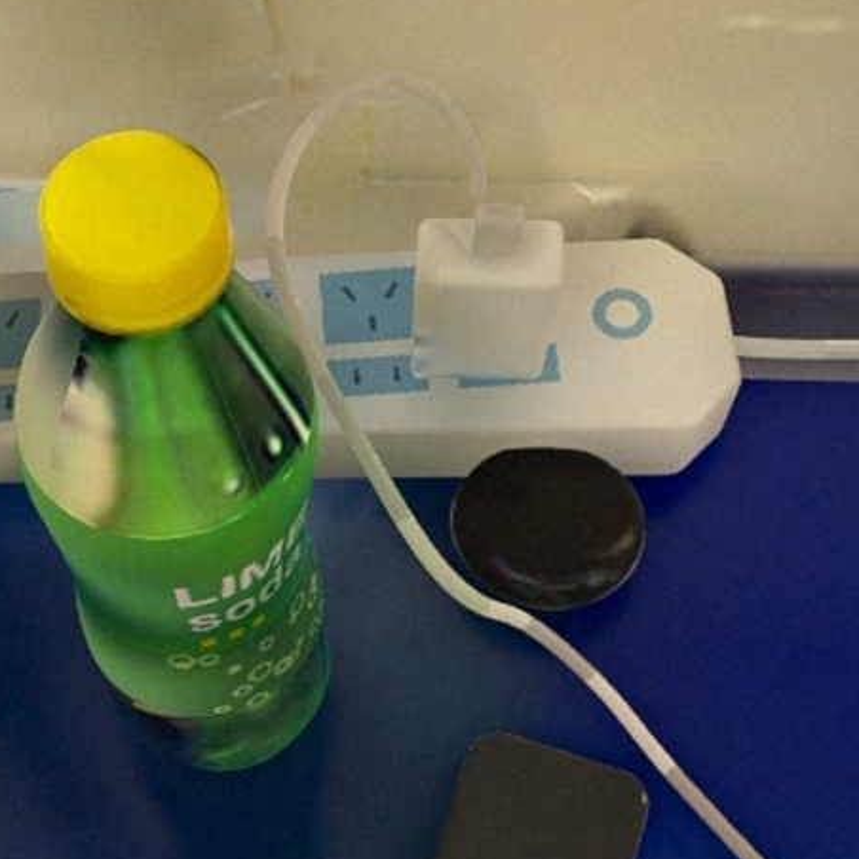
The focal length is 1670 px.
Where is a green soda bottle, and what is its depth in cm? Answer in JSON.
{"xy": [111, 447], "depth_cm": 31.2}
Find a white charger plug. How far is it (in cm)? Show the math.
Position in the image: (502, 331)
Opposite edges: (414, 288), (560, 295)
Size in pixels = √((560 − 414)² + (295 − 288)²) = 146 px
Physical size ≈ 4.0 cm
Distance from the camera = focal length × physical size / size in pixels = 1670 × 4.0 / 146 = 45.8 cm
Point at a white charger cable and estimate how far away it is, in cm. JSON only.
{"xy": [447, 109], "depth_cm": 41.7}
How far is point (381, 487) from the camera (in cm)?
36.7
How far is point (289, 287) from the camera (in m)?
0.376
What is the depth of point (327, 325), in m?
0.507
